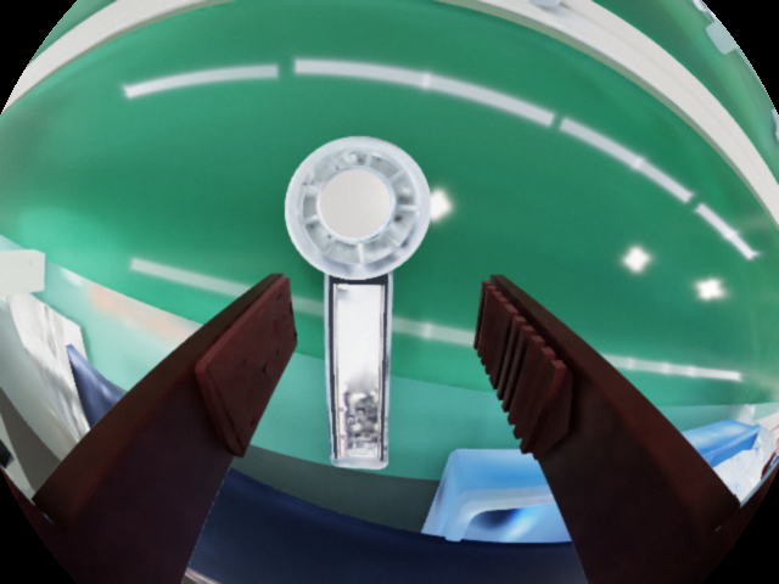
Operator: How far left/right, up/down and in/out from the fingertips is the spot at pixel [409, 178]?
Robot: 8 millimetres to the right, 36 millimetres up and 39 millimetres forward.
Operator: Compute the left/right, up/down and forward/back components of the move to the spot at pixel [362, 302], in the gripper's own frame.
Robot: 11 millimetres to the left, 16 millimetres down and 45 millimetres forward.
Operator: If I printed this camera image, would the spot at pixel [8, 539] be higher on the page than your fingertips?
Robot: Nope.
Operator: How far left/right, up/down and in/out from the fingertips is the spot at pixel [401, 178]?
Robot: 5 millimetres to the right, 36 millimetres up and 44 millimetres forward.
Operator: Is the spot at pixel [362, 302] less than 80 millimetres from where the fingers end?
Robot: Yep.
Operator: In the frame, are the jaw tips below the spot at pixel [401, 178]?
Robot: Yep.
